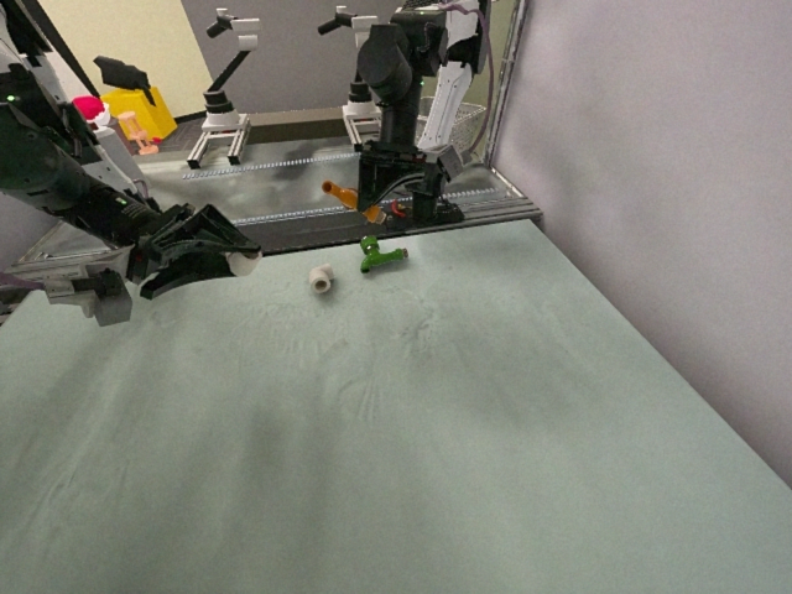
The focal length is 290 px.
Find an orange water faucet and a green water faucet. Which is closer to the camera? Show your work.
Orange water faucet: pixel (352, 197), depth ≈ 46.7 cm
Green water faucet: pixel (370, 250), depth ≈ 61.0 cm
Depths: 46.7 < 61.0
Closer: orange water faucet
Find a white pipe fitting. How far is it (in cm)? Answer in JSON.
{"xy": [316, 275], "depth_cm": 54.6}
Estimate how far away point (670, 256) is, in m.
0.477
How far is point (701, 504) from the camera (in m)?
0.337
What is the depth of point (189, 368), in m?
0.460
